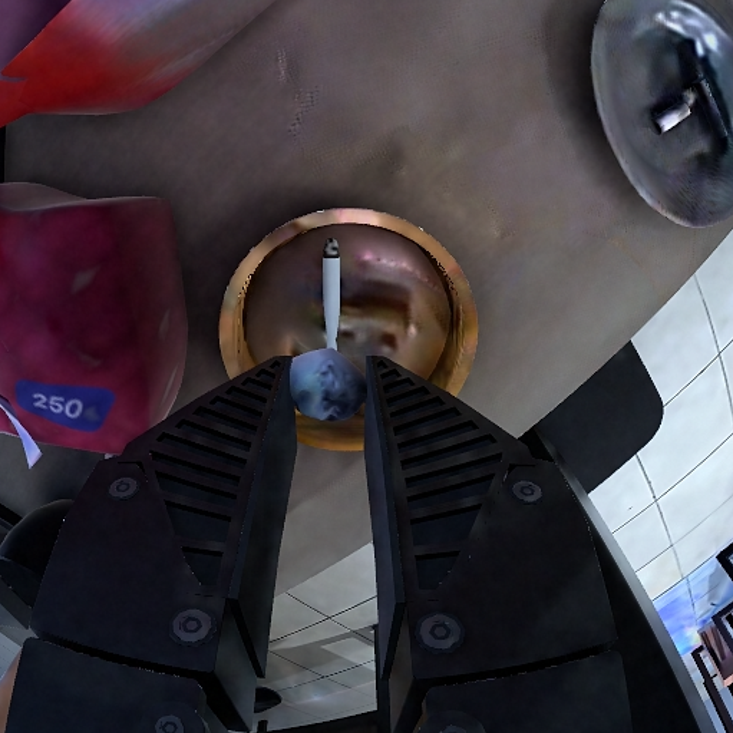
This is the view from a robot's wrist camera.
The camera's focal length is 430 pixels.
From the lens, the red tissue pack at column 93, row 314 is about 11.0 cm away.
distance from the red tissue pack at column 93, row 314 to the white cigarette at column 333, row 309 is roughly 8.9 cm
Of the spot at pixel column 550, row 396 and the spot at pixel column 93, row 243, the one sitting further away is the spot at pixel column 550, row 396.
